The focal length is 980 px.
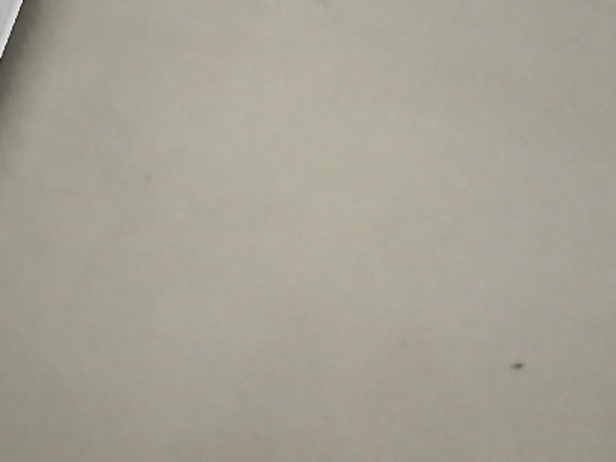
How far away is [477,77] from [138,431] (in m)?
0.141

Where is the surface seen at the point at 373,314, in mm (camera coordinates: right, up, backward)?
(18, -23, -269)

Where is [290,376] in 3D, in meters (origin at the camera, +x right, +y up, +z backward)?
(-0.005, -0.039, -0.263)

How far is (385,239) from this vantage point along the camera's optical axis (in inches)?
10.83

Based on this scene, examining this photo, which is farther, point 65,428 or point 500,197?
point 500,197

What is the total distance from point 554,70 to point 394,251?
7.5 cm

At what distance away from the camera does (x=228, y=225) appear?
275mm

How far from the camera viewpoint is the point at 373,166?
28.1 cm

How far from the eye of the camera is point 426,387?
26.3 cm

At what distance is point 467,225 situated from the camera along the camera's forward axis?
0.909 ft

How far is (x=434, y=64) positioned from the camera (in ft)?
0.956

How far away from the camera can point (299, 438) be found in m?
0.258

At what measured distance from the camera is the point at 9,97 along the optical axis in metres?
0.284

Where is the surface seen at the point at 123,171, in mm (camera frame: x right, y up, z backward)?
(-53, 17, -278)

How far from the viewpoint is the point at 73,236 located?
27.2 centimetres

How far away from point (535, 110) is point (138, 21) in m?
0.121

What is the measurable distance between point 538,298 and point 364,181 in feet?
0.191

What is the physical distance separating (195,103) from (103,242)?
1.92 inches

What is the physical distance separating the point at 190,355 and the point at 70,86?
3.44 inches
